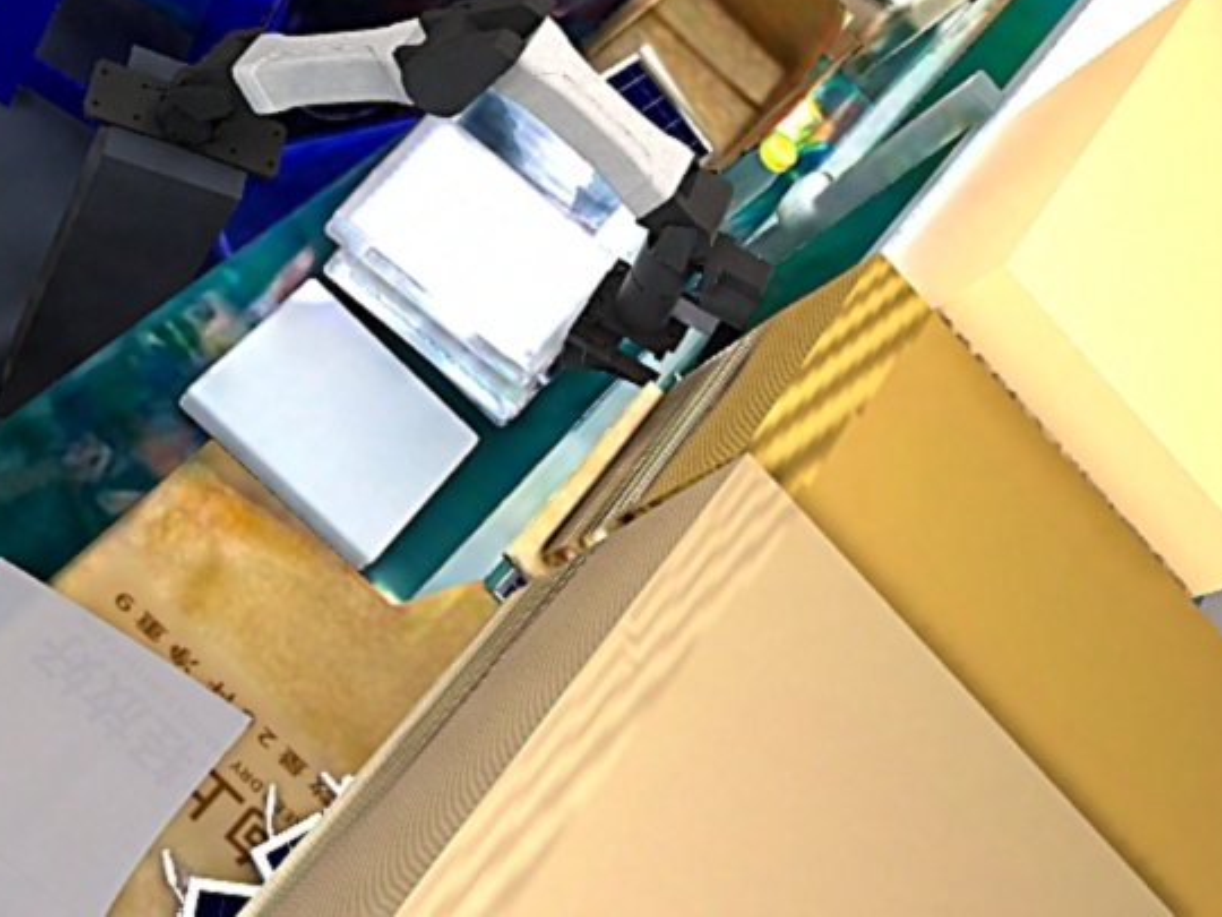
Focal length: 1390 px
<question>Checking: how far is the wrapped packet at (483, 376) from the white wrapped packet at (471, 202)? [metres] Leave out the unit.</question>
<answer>0.18</answer>
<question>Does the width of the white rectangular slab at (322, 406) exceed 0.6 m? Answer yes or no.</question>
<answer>No</answer>
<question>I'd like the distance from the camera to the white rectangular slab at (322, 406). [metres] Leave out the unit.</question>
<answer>1.35</answer>
